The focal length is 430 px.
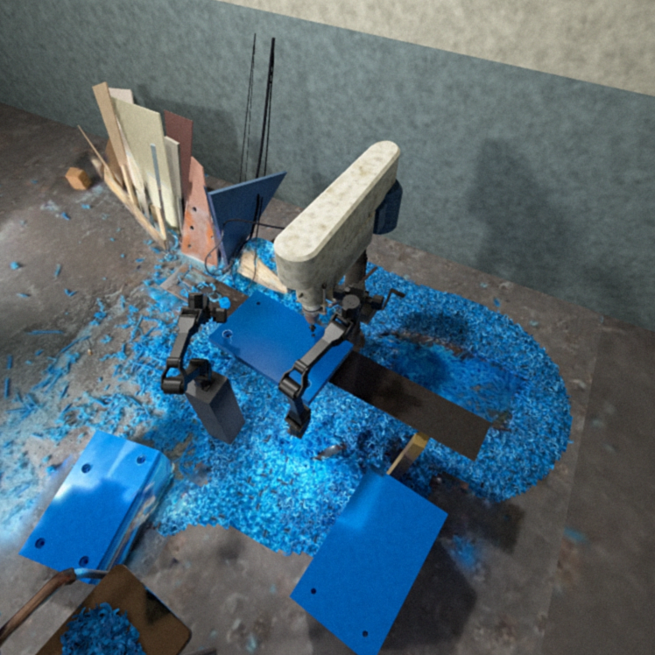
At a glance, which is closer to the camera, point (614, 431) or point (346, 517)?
point (346, 517)

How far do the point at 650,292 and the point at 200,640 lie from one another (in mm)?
2903

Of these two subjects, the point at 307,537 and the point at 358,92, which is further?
the point at 358,92

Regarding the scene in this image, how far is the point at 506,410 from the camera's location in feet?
7.788

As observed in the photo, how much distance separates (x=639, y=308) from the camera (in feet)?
8.469

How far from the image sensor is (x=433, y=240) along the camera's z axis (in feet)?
9.586

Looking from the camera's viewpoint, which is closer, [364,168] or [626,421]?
[364,168]

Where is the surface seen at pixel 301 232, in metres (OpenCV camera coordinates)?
(-0.089, -0.330, 1.493)

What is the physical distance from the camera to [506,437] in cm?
227.1

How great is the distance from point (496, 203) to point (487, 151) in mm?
328

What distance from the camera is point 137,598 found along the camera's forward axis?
162.2cm

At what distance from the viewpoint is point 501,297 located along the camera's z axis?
2802 millimetres

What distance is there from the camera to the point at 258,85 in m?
2.647

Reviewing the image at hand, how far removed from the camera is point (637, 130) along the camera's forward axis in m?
1.919

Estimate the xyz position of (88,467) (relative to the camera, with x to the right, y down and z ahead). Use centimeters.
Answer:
(-111.1, 64.7, 199.9)

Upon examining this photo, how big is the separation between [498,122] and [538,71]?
0.275 metres

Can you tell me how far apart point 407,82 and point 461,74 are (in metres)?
0.280
